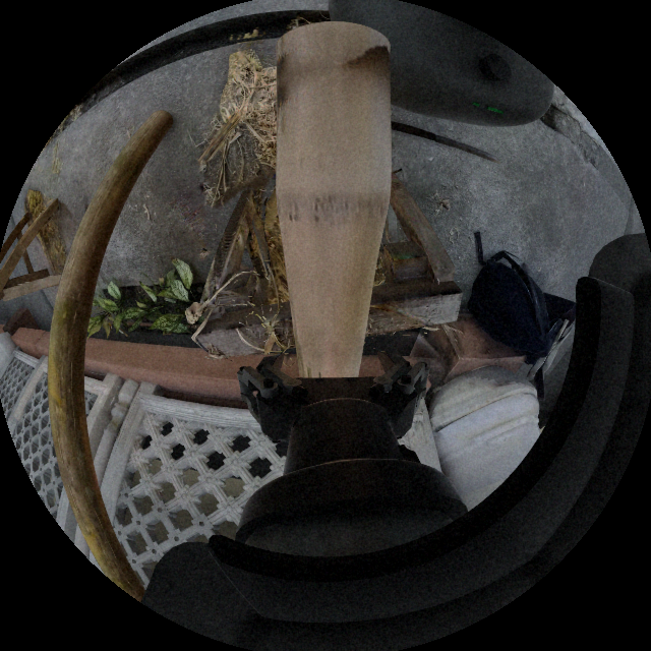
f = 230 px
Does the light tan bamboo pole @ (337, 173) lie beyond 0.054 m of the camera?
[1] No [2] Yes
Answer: [2] Yes
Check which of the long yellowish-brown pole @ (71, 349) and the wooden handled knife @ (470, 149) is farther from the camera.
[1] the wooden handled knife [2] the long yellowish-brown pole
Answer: [1] the wooden handled knife
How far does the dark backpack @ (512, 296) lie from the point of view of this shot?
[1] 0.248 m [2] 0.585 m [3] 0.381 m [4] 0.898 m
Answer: [2] 0.585 m
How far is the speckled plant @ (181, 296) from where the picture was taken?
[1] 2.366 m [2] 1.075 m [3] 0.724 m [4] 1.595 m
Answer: [3] 0.724 m
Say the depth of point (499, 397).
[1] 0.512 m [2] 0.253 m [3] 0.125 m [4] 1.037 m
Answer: [1] 0.512 m
